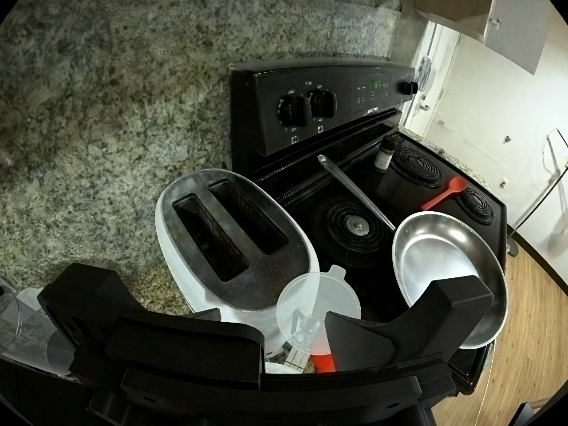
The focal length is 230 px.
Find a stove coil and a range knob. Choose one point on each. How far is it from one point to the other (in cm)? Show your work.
Stove coil: pixel (355, 222), depth ≈ 48.2 cm
Range knob: pixel (301, 117), depth ≈ 34.5 cm
Difference in the image plane ≈ 21.1 cm
Depth difference = 48.2 - 34.5 = 13.7 cm
Straight-line distance = √(difference in the image plane² + depth difference²) = √(21.1² + 13.7²) = 25.2 cm
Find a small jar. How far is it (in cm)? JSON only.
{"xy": [382, 164], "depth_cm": 62.1}
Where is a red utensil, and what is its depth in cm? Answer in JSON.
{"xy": [454, 183], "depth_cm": 63.4}
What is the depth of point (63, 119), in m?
0.17
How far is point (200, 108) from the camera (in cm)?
32.3
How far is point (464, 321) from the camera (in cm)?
4.6
